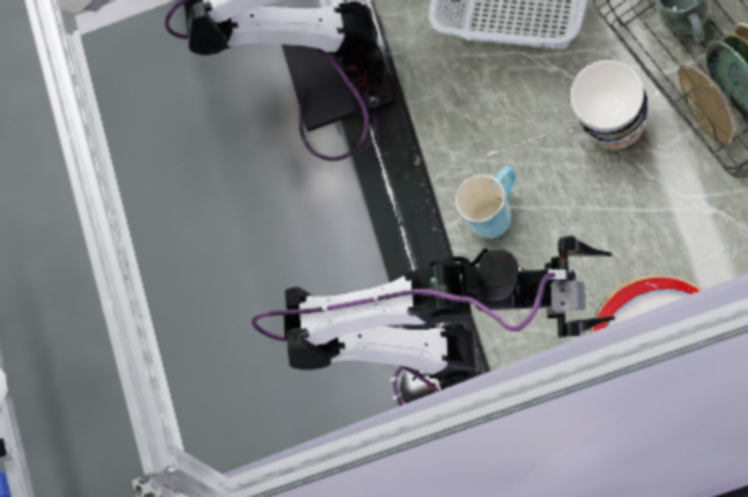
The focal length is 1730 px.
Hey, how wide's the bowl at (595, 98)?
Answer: approx. 0.12 meters
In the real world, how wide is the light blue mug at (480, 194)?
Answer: approx. 0.09 meters
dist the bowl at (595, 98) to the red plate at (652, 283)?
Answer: approx. 0.34 meters
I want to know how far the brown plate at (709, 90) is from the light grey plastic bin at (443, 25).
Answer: approx. 0.48 meters
